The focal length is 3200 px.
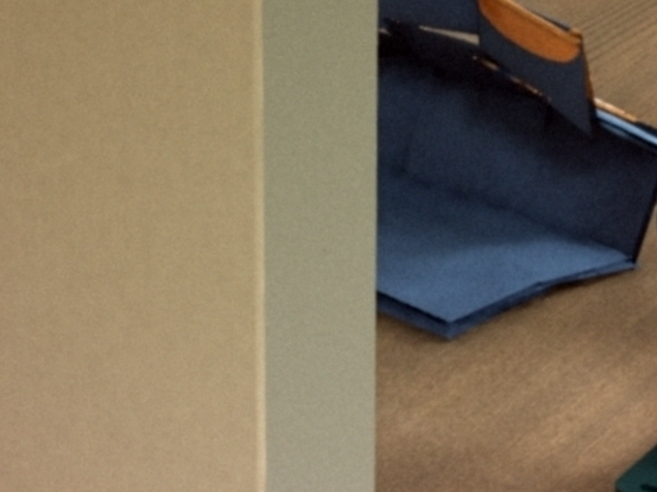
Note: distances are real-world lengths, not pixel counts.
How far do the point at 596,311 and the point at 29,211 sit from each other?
2.401 ft

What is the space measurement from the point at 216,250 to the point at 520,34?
723mm

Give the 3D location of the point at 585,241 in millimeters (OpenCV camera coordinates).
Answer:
(145, -2, 1806)

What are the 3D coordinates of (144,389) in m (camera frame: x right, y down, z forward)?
(-0.061, 0.048, 1.064)

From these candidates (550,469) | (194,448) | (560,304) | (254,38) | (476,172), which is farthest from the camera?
(476,172)

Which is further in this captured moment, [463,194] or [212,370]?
[463,194]

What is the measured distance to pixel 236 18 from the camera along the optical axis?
0.99m

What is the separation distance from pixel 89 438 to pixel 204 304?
0.249ft

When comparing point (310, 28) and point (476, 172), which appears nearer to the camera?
point (310, 28)

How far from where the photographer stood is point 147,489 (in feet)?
3.54

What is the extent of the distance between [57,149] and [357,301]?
0.11 meters

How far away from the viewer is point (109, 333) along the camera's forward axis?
106.2 cm

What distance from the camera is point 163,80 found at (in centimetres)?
101.3

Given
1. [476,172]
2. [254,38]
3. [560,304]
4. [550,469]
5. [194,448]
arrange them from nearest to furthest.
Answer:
1. [254,38]
2. [194,448]
3. [550,469]
4. [560,304]
5. [476,172]

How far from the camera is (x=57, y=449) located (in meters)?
1.09

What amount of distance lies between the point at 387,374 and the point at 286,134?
675 millimetres

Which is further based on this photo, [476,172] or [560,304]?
[476,172]

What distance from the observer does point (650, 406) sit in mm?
1644

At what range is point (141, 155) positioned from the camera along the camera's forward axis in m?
1.03

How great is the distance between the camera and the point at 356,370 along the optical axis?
1046 mm

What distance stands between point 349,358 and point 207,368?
0.05 m

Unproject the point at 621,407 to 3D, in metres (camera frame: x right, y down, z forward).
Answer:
(0.150, 0.083, 1.642)

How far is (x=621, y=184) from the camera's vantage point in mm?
1798
